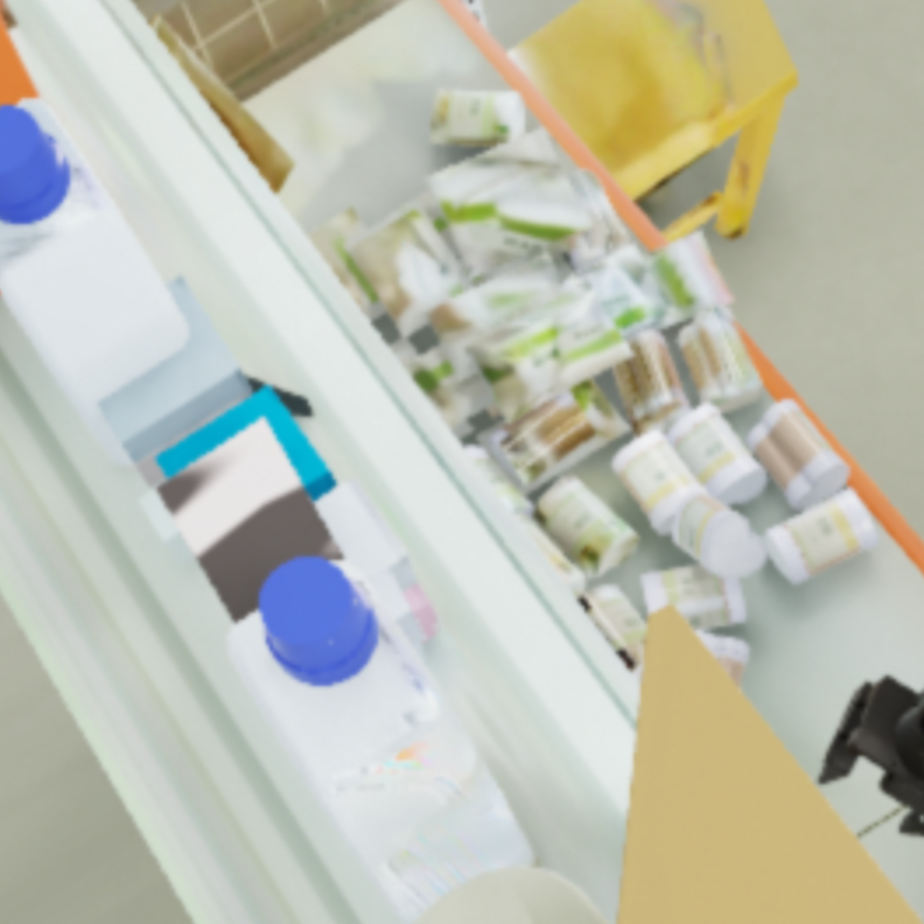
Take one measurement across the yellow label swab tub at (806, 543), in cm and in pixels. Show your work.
Real size ≈ 6.9 cm
Edge pixels: (773, 560), (853, 520)
Size in pixels = √((853 - 773)² + (560 - 520)²) = 89 px
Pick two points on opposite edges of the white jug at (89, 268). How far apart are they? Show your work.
Real size ≈ 8.9 cm
Edge pixels: (14, 315), (136, 239)
Size in pixels = √((136 - 14)² + (315 - 239)²) = 144 px
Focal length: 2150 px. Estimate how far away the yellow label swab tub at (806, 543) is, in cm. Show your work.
Distance = focal length · real size / size in pixels = 2150 · 6.9 / 89 = 166.7 cm
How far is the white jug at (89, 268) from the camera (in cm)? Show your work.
Distance = focal length · real size / size in pixels = 2150 · 8.9 / 144 = 132.9 cm
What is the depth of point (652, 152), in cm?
268.7
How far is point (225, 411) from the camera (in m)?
1.410
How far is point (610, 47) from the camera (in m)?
2.762
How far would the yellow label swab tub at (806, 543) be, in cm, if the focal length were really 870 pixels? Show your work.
Distance = focal length · real size / size in pixels = 870 · 6.9 / 89 = 67.4 cm
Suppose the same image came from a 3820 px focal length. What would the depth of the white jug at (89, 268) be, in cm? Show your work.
Distance = focal length · real size / size in pixels = 3820 · 8.9 / 144 = 236.1 cm
